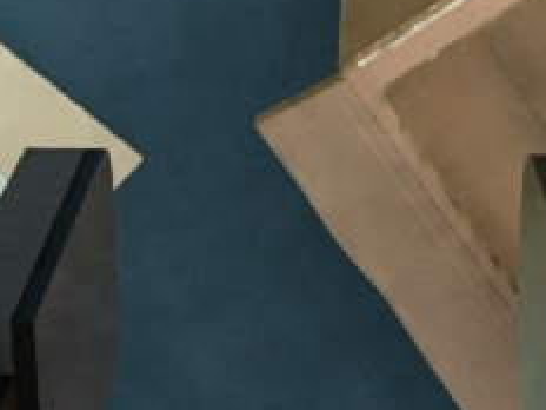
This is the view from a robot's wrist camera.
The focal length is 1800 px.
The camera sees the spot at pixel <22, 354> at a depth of 12 centimeters.
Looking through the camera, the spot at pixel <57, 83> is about 29 centimeters away.
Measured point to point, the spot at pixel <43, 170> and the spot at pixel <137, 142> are 14 centimeters apart.
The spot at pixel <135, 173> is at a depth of 29 centimeters.
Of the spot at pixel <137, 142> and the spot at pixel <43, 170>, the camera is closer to the spot at pixel <43, 170>.
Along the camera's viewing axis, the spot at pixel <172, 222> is 30 centimeters out.
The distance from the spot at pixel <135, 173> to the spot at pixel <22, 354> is 17 centimeters.
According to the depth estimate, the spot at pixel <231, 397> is 31 centimeters from the camera.
